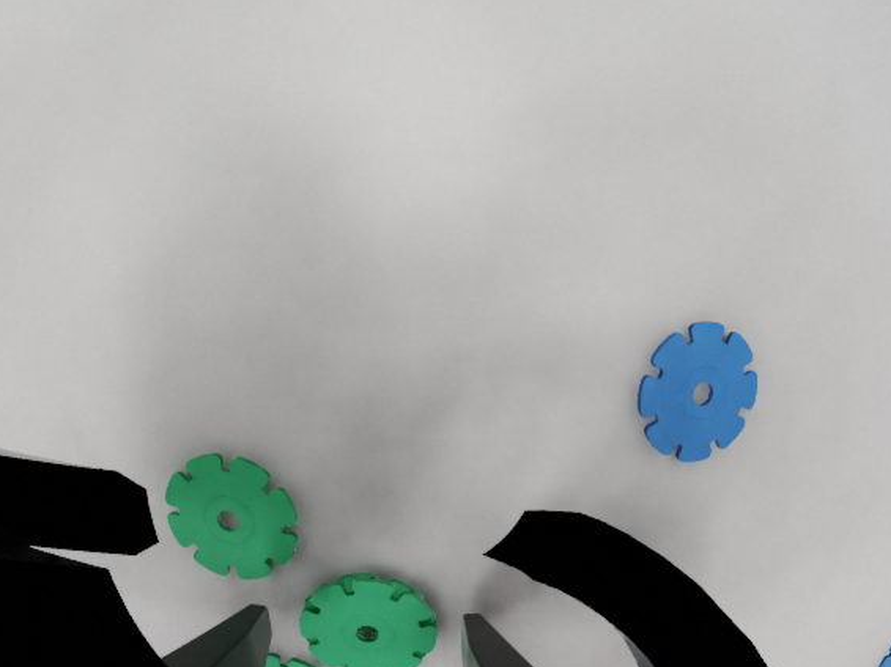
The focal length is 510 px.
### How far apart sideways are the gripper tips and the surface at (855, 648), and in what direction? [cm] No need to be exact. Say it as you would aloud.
eighteen centimetres right

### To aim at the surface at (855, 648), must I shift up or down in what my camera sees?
down

